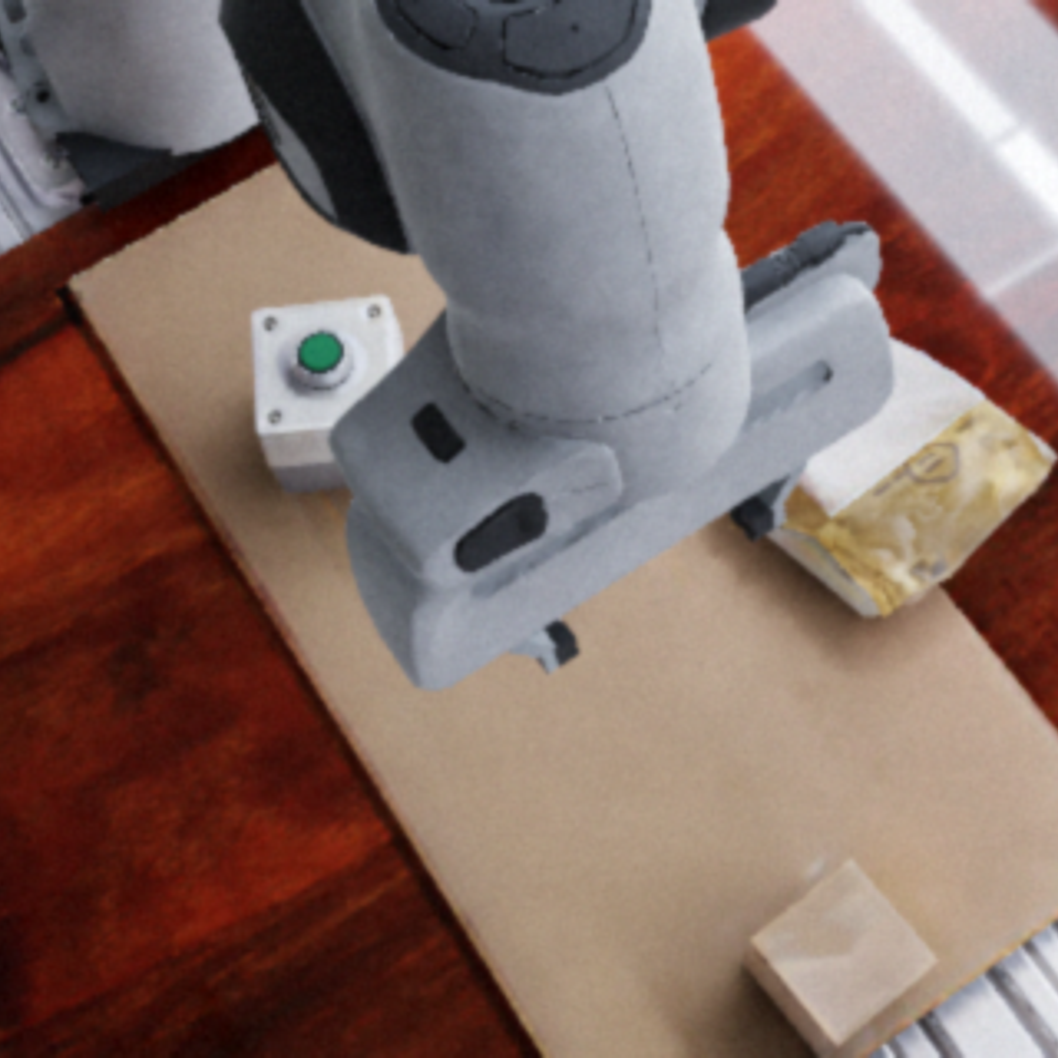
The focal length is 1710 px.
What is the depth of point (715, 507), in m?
0.593
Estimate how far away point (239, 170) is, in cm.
99.1
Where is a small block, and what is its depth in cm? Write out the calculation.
Pixel: (831, 976)
Edges: (792, 905), (881, 1011)
Size in pixels = sqrt((881 - 792)^2 + (1011 - 905)^2) = 138 px
Real size: about 5.7 cm
Distance = focal length * real size / size in pixels = 1710 * 5.7 / 138 = 70.6 cm
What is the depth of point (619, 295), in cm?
44.2
